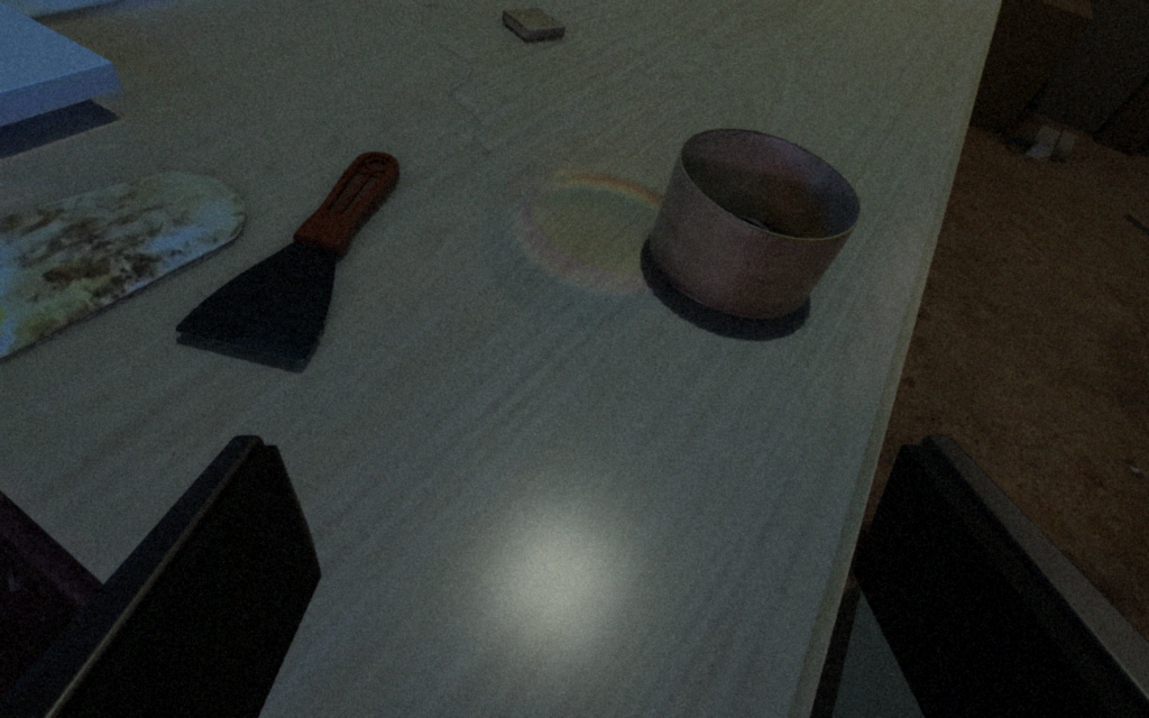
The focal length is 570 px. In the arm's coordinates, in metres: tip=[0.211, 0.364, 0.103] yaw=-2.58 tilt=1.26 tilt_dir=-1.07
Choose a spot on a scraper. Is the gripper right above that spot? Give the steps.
Scraper: pixel (277, 285)
Going straight down, the gripper lands at: (505, 700)
Error right in the picture ~ -0.130 m
Error up in the picture ~ 0.181 m
Picture right, in the arm's axes = (cos(yaw), sin(yaw)) = (cos(-2.58), sin(-2.58)) = (-0.846, -0.533)
Picture up, in the arm's axes = (-sin(yaw), cos(yaw)) = (0.533, -0.846)
Move = error right * picture right + error up * picture up = -0.130 * (-0.846, -0.533) + 0.181 * (0.533, -0.846) = (0.206, -0.084) m
Goal = tip + move = (0.211, 0.364) + (0.206, -0.084) = (0.417, 0.280) m
Distance to move = sqrt(0.206**2 + (-0.084)**2) = 0.222 m
Lined up (within 0.02 m)? 0.222 >= 0.02, so no
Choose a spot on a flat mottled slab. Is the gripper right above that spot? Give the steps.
Flat mottled slab: pixel (178, 230)
Going straight down, the gripper lands at: (505, 700)
Error right in the picture ~ -0.193 m
Error up in the picture ~ 0.217 m
Picture right, in the arm's axes = (cos(yaw), sin(yaw)) = (cos(-2.58), sin(-2.58)) = (-0.846, -0.533)
Picture up, in the arm's axes = (-sin(yaw), cos(yaw)) = (0.533, -0.846)
Move = error right * picture right + error up * picture up = -0.193 * (-0.846, -0.533) + 0.217 * (0.533, -0.846) = (0.279, -0.081) m
Goal = tip + move = (0.211, 0.364) + (0.279, -0.081) = (0.490, 0.283) m
Distance to move = sqrt(0.279**2 + (-0.081)**2) = 0.291 m
Lined up (within 0.02 m)? 0.291 >= 0.02, so no
